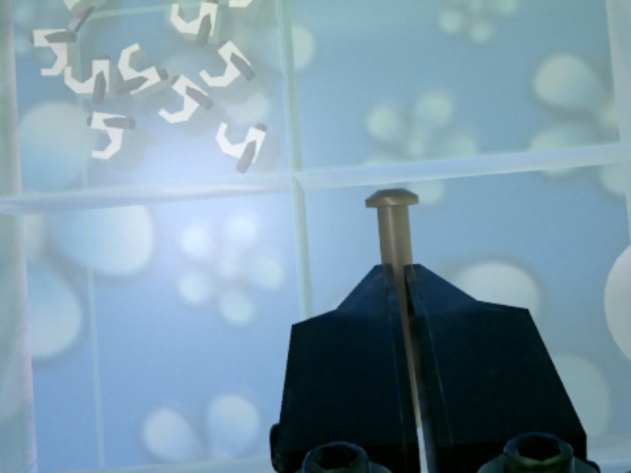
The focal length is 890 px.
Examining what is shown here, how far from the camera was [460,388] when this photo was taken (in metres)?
0.085

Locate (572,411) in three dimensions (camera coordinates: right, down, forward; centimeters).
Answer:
(2.3, 1.5, 7.9)

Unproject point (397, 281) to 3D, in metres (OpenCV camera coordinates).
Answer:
(0.012, 0.007, 0.131)

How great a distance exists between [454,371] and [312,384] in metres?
0.014

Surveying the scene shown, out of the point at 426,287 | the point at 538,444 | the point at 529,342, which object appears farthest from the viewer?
the point at 426,287

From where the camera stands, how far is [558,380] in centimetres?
8.4

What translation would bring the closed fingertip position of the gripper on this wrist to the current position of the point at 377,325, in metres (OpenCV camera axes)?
(-0.006, 0.004, -0.039)

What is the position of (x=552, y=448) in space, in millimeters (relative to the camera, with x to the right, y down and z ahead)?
(18, 16, 68)

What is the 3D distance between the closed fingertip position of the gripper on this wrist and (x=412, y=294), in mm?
26

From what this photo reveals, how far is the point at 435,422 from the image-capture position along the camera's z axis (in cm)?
8.0

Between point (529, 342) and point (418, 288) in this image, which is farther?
point (418, 288)

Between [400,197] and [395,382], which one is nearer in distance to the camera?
[395,382]

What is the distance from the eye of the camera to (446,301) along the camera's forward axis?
0.350ft

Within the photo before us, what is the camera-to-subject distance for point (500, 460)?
0.233 ft

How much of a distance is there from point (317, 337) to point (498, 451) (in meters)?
0.028

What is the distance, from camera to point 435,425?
79 mm

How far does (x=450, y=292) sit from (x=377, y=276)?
1.5 centimetres

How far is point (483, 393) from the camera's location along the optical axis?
8.4cm

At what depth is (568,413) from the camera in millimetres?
79

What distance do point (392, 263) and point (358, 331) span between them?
0.035 meters

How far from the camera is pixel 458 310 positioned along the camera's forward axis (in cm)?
10.2

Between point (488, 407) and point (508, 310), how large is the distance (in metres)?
0.021

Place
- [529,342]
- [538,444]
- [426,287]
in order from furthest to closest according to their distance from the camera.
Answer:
1. [426,287]
2. [529,342]
3. [538,444]

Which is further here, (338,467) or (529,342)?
(529,342)
